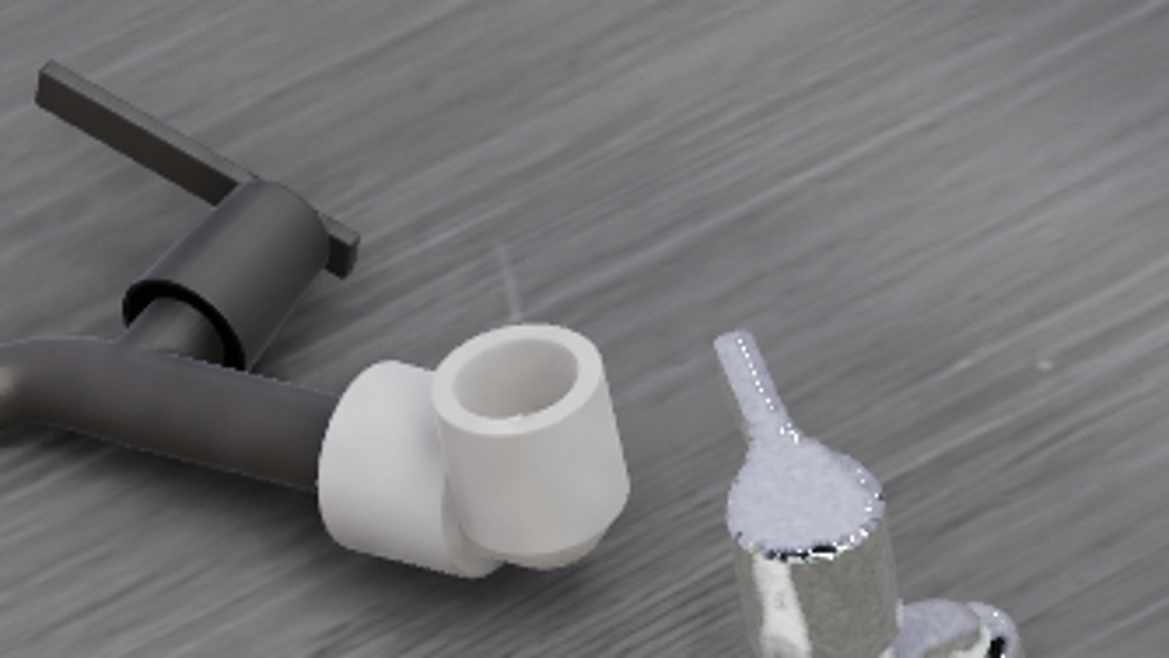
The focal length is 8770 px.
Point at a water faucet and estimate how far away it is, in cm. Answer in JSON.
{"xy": [831, 519], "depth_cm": 160.2}
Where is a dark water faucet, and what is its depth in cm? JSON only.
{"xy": [232, 414], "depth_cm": 172.5}
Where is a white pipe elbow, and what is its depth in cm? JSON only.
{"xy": [481, 491], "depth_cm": 167.9}
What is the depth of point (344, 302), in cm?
179.4
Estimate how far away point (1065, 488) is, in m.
1.73
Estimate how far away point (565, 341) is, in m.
1.69
